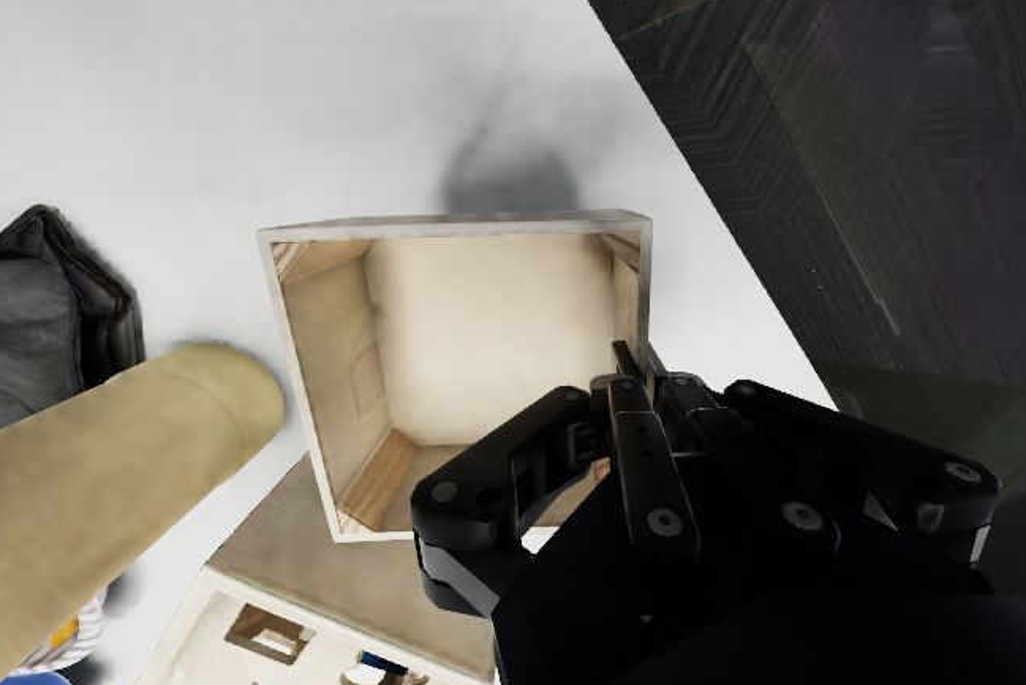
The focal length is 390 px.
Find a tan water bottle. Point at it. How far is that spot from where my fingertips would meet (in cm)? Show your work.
Where the fingertips would meet: pixel (630, 361), depth ≈ 17.1 cm
Tan water bottle: pixel (81, 470), depth ≈ 17.6 cm
Forward = object depth − fingertip depth = 17.6 − 17.1 = 0.5 cm
Right of the fingertips ≈ -24.9 cm
Down from the fingertips ≈ 5.1 cm
Total distance = √(forward² + right² + down²) = √(0.5² + (-24.9)² + 5.1²) = 25.4 cm
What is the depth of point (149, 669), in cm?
17.3
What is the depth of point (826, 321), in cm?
108.3
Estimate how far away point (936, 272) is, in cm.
104.9
